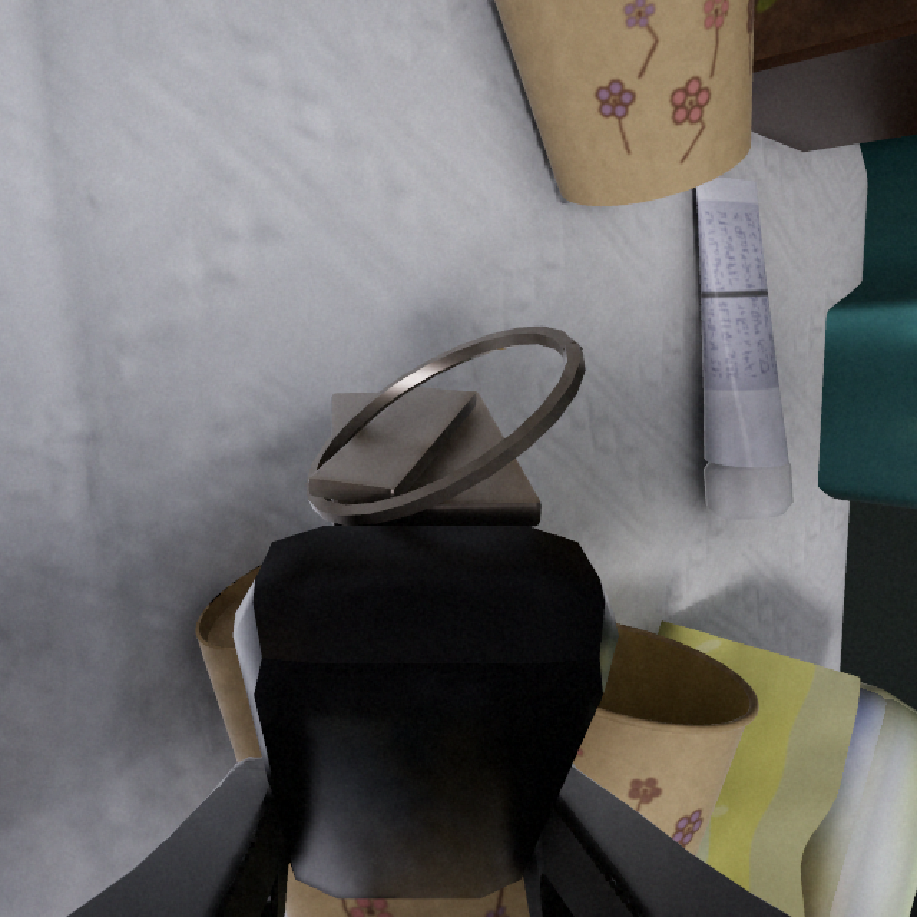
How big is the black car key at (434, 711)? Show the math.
Actual size ≈ 5.6 cm
Edge pixels: (394, 381), (458, 898)
Size in pixels = √((458 - 394)² + (898 - 381)²) = 521 px
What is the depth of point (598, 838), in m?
0.07
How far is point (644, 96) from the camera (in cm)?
20.8
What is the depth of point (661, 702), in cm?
27.0
